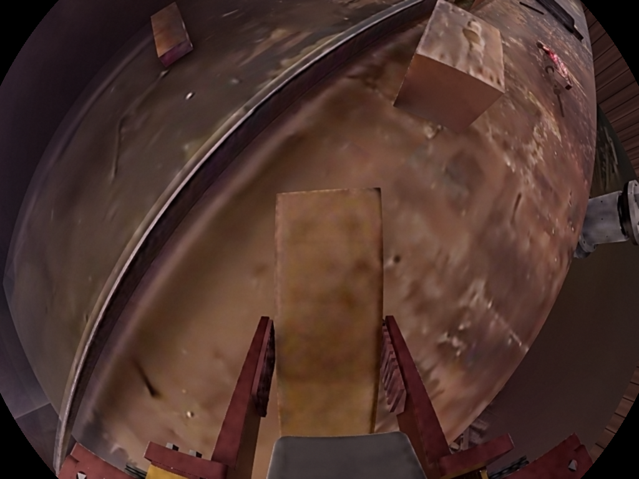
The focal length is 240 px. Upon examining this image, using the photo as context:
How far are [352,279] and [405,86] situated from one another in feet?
0.50

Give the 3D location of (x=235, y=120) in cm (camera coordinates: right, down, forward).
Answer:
(-7.3, -10.4, 18.6)

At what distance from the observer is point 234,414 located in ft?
0.21

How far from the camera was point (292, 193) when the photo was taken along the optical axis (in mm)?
110

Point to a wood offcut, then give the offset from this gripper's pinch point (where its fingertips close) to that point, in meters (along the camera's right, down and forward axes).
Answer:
(337, 300), offset (0.004, -0.021, -0.009)

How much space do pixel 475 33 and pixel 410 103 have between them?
94 mm

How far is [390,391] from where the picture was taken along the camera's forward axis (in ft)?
0.28

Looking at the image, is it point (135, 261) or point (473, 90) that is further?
point (135, 261)

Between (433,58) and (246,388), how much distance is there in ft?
0.67

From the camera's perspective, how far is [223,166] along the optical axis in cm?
17.9

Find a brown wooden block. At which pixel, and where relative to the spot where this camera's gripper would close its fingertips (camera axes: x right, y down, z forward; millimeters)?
(454,97), offset (99, -156, 28)

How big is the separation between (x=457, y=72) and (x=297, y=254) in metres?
0.16

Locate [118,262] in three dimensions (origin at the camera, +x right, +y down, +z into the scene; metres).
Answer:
(-0.190, 0.022, 0.176)

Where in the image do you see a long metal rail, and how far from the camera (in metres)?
(198, 184), 0.166 metres

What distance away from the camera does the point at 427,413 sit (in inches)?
2.46

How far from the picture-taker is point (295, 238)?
0.357 ft

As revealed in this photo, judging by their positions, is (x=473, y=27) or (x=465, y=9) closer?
(x=473, y=27)

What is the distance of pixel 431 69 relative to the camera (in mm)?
127

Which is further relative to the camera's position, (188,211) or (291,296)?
(188,211)

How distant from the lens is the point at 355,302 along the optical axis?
10.8cm
